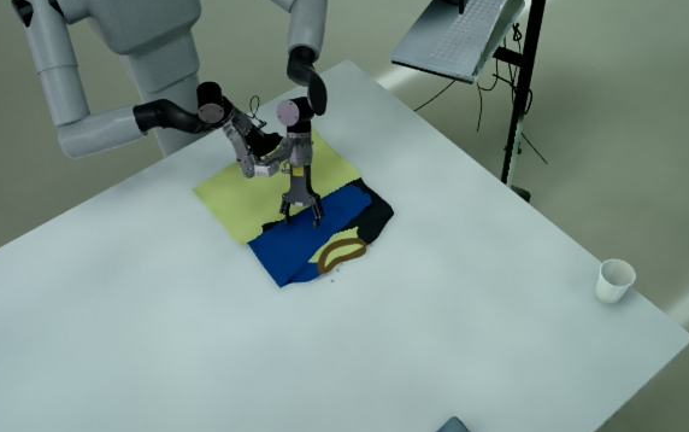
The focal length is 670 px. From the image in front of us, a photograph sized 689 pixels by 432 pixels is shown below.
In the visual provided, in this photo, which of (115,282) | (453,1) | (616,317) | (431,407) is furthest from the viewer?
(453,1)

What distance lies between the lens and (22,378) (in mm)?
1431

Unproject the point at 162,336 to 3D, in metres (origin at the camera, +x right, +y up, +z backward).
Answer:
(-0.404, -0.265, -1.475)

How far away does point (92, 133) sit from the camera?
1.494 meters

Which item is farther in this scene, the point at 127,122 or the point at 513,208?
the point at 513,208

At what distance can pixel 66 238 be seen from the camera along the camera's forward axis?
1.658 m

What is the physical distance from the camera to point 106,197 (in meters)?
1.733

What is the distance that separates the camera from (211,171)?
5.796 ft

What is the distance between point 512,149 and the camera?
81.51 inches

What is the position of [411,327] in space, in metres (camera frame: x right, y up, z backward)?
(0.145, -0.241, -1.454)

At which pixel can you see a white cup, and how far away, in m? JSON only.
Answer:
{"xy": [614, 289], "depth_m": 1.408}

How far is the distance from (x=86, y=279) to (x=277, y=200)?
49.5cm

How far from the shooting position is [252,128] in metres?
1.586

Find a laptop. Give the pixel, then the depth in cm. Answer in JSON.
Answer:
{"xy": [457, 56], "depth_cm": 178.5}

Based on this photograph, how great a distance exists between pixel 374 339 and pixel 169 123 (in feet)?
2.168

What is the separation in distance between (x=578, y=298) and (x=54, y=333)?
1167 mm

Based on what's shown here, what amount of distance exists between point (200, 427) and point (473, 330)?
23.79 inches

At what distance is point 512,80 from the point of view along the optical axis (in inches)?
83.23

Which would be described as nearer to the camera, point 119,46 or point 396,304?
point 396,304
